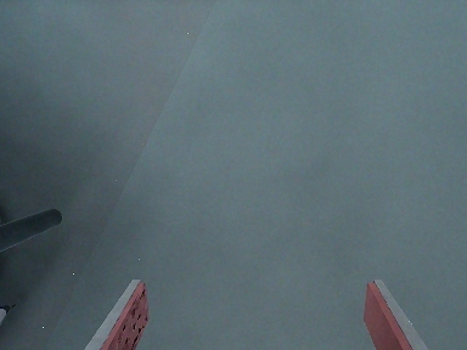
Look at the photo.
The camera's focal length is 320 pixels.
distance left right from fingers to the spot at pixel (398, 158)?
=> right by 22 cm
For alignment with the spot at pixel (388, 116), what lateral step should the arm take?
=> right by 20 cm
For this image, determine the depth of the spot at pixel (388, 116).
=> 50 cm
Tell the distance of the fingers tips to the spot at pixel (266, 185).
=> 35 cm
What's the along-axis gap between the gripper tips and the spot at pixel (398, 158)?
=> 38 cm
